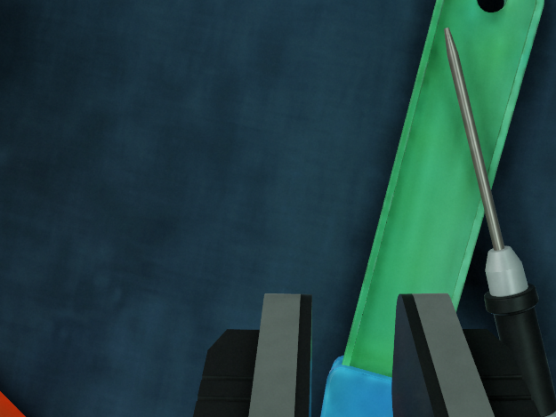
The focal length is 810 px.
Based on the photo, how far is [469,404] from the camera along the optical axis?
90 millimetres

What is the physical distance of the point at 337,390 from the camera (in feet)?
0.733

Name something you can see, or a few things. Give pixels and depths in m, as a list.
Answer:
- black screwdriver (516, 298): 0.214 m

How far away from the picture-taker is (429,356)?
9.9 cm

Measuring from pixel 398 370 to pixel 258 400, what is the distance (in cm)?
3.1

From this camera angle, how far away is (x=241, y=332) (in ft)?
0.365

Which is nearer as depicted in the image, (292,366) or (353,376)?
(292,366)

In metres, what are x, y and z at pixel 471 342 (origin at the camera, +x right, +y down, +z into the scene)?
(0.026, 0.018, 0.108)

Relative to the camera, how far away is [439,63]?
223 mm

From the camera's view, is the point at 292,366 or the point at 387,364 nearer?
the point at 292,366

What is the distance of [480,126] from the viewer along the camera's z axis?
0.726 feet

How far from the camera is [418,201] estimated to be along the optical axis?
225 mm

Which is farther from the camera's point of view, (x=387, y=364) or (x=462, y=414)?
(x=387, y=364)

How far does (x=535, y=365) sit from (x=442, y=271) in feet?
0.115

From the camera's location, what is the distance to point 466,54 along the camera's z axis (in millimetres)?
222

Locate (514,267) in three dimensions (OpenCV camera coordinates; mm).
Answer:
(63, 16, 216)

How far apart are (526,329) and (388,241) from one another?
0.143ft
